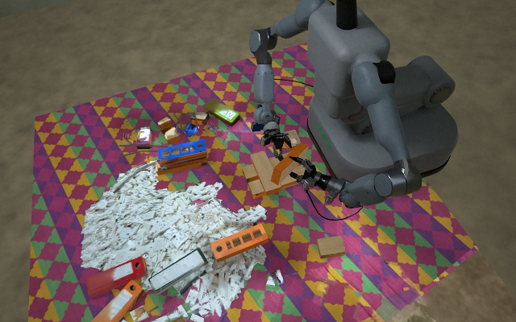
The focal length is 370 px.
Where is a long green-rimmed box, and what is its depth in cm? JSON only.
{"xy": [179, 266], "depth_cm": 153.8}
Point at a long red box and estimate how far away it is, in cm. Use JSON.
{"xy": [137, 266], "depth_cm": 157.5}
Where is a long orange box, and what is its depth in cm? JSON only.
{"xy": [114, 312], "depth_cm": 148.5}
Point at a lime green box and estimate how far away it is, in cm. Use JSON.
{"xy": [229, 119], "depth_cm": 207.9}
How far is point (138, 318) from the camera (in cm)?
149.8
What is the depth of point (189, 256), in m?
1.555
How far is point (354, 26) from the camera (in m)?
1.248
